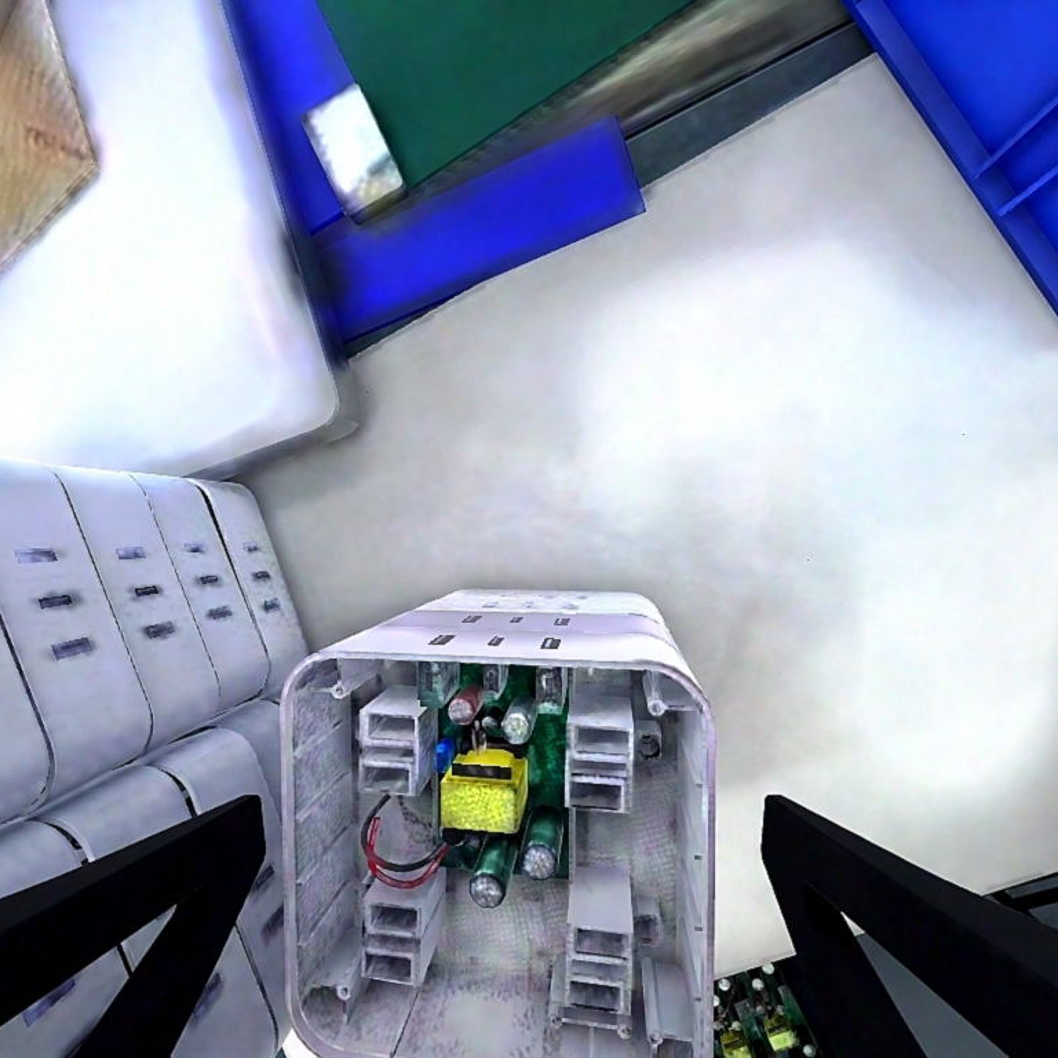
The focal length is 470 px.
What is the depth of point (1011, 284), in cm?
16.9
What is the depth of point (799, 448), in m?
0.181
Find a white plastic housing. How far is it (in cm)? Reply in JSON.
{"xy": [72, 667], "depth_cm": 12.0}
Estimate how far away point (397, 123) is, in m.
0.195
